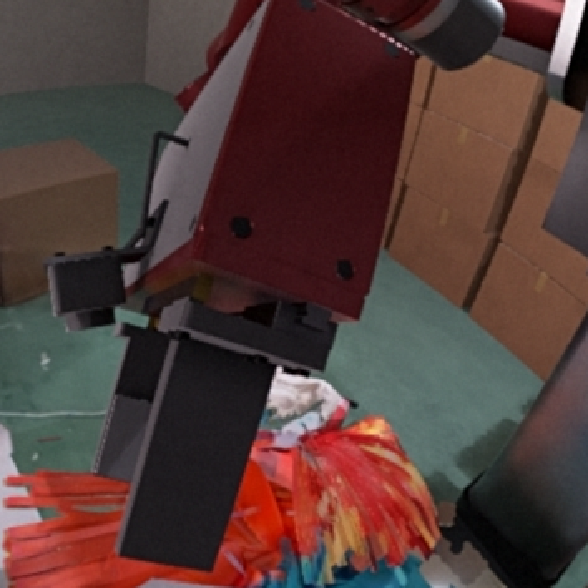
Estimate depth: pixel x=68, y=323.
Roughly 159mm.
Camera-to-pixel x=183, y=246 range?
About 119mm from the camera.
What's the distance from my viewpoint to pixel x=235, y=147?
113mm or so.
